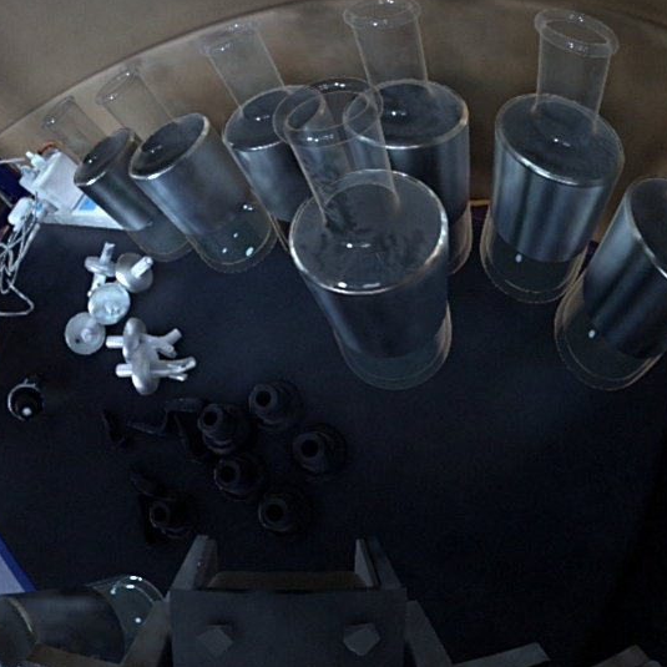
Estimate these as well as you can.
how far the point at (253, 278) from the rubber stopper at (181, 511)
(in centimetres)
16.2

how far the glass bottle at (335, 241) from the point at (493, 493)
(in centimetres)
14.7

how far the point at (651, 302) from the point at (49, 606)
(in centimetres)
29.0

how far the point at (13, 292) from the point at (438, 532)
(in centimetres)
52.7

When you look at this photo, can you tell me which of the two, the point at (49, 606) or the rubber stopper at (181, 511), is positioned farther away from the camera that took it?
rubber stopper at (181, 511)

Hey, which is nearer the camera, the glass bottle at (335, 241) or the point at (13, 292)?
glass bottle at (335, 241)

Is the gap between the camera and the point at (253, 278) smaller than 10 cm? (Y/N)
N

